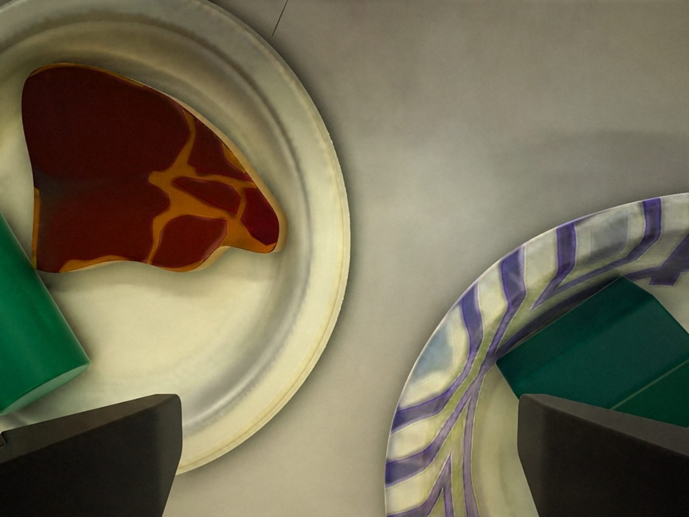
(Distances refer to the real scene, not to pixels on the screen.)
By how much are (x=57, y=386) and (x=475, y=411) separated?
0.130m

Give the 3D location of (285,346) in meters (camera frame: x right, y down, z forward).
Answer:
(-0.017, 0.025, 0.185)

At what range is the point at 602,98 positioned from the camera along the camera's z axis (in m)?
0.186

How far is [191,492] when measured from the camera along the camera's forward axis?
0.685ft

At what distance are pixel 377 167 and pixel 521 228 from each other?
0.047 m

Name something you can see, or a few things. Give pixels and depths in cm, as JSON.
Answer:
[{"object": "toy steak", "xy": [157, 180], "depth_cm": 19.1}]

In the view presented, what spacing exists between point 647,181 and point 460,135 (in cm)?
5.5

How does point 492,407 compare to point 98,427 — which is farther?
point 492,407

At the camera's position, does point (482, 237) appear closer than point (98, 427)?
No

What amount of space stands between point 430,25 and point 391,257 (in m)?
0.070

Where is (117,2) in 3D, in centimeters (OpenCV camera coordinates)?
(-6.7, -7.5, 19.0)

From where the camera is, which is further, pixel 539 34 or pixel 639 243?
pixel 539 34

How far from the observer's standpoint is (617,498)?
0.075 metres

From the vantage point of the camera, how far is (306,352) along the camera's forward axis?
18.4 centimetres

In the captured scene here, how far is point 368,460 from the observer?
0.199 metres

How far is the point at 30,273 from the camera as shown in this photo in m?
0.198

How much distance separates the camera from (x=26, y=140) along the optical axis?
0.653 feet

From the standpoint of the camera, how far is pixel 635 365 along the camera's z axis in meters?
0.148
